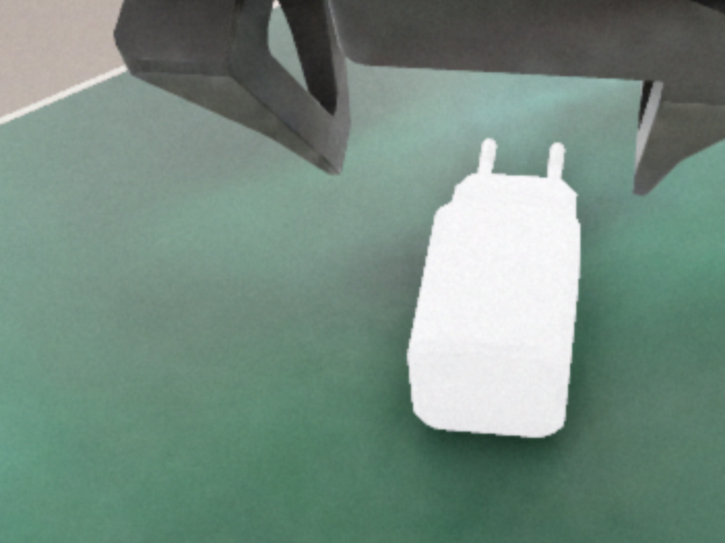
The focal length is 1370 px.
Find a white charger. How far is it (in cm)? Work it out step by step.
Pixel: (509, 232)
Edge pixels: (423, 278), (578, 294)
Apparent size = √((578 − 423)² + (294 − 278)²) = 156 px
True size ≈ 3.8 cm
Distance = focal length × true size / apparent size = 1370 × 3.8 / 156 = 33.4 cm
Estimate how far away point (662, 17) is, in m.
0.201
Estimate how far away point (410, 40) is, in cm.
20.9
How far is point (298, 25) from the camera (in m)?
0.276
